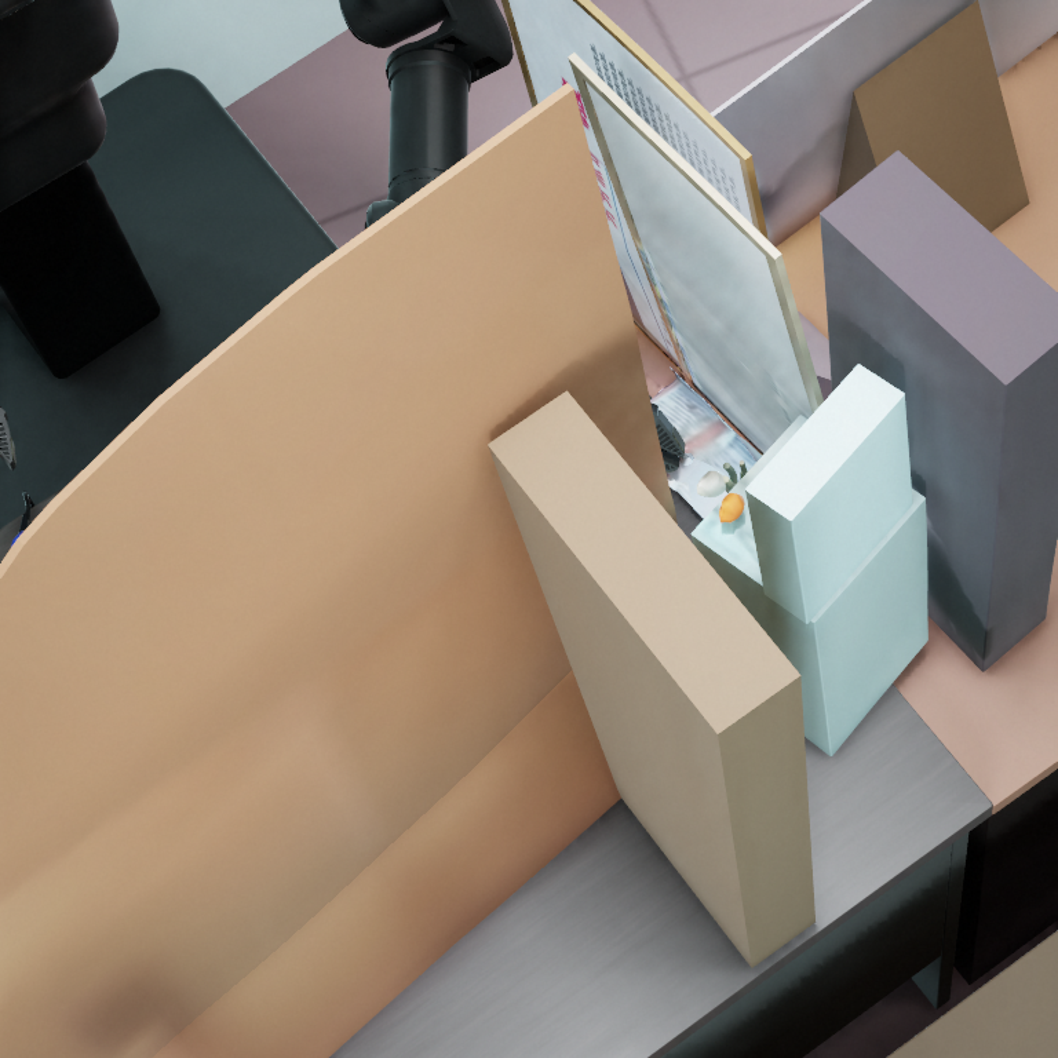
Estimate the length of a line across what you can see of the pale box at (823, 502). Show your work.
Actual size: about 18.3 cm
Edge pixels: (760, 574), (906, 409)
Size in the image = sqrt((906 - 760)^2 + (574 - 409)^2) = 220 px
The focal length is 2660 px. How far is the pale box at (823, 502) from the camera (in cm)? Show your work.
Depth = focal length * actual size / size in the image = 2660 * 18.3 / 220 = 221.3 cm
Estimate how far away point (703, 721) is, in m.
1.806
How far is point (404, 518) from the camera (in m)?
1.897
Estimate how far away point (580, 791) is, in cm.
236.9
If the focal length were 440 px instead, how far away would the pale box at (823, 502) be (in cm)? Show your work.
Depth = focal length * actual size / size in the image = 440 * 18.3 / 220 = 36.6 cm
